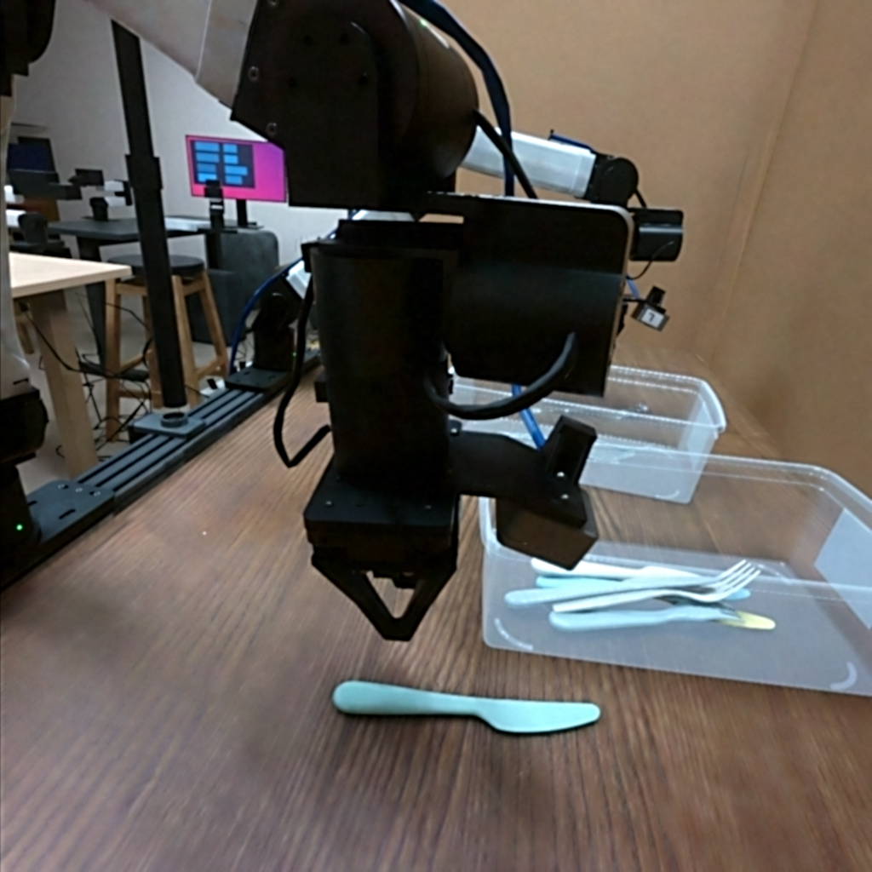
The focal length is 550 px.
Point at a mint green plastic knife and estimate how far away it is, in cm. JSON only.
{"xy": [368, 699], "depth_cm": 35.3}
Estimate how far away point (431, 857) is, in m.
0.281
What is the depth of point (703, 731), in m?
0.359
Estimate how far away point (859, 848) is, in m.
0.299
